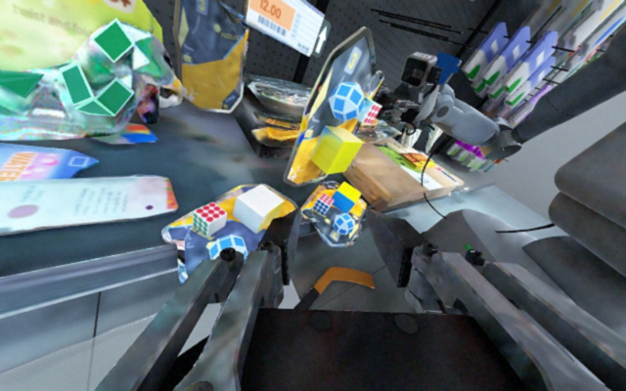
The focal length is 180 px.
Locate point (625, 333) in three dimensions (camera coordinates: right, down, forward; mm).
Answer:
(495, 219, 287)

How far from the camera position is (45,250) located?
0.185 metres

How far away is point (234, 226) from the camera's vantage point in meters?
0.292

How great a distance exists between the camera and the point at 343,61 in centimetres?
21.3

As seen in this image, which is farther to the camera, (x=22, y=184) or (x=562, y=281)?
(x=562, y=281)

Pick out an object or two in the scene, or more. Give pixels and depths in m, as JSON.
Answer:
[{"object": "white toy card pack", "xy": [147, 199], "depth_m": 0.242}]

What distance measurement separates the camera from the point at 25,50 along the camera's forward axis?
196 mm

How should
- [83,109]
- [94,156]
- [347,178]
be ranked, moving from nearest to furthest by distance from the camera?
[83,109], [94,156], [347,178]

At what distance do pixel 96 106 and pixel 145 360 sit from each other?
0.347m

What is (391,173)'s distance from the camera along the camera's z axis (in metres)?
0.604

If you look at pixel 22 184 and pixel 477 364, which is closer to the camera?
pixel 477 364

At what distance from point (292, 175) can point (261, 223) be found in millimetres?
93

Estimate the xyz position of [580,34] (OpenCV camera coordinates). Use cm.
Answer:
(110.4, -66.4, 74.8)

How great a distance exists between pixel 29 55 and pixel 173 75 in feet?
0.419

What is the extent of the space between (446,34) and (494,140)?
67.7cm

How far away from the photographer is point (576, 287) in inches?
13.59

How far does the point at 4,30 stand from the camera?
0.183m

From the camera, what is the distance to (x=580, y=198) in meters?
0.305
